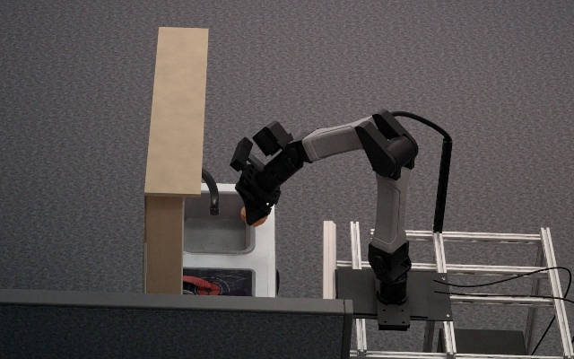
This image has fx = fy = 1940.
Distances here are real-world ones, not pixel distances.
A straight line from the point at (526, 223) to the point at (159, 126) would be 1.88 m long.
Along the camera's viewing axis, the point at (438, 195) is 4.47 m out.
The scene depth at the point at (191, 112) is 4.13 m.
The point at (424, 115) sits 6.11 m from the camera.
Out of the point at (159, 126) and the point at (140, 207), the one further from the camera is the point at (140, 207).
Seen from the camera, the point at (94, 262) lies at a depth of 5.42 m.
The estimated depth of the point at (526, 223) from the camera is 5.67 m.
The segment joining the point at (94, 262) and the point at (424, 115) has a length of 1.27 m.
